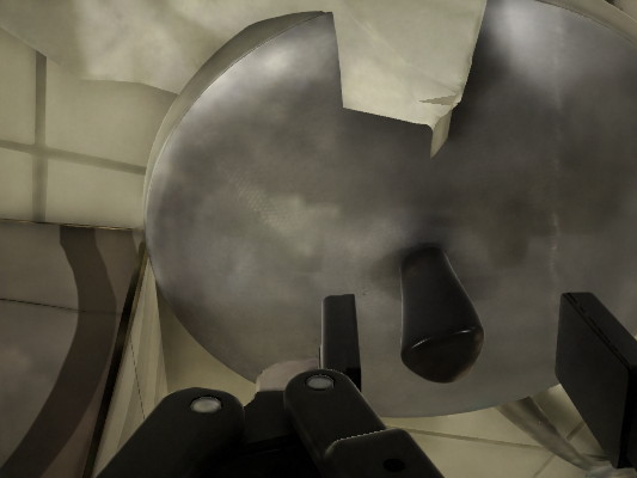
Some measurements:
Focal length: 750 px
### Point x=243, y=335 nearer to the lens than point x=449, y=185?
no

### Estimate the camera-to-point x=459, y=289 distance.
18.5 centimetres

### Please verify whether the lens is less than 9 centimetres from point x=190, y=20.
no

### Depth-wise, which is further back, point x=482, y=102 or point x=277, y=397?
point x=482, y=102

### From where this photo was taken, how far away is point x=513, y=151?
17.9 centimetres

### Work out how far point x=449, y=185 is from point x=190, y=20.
7.4 centimetres

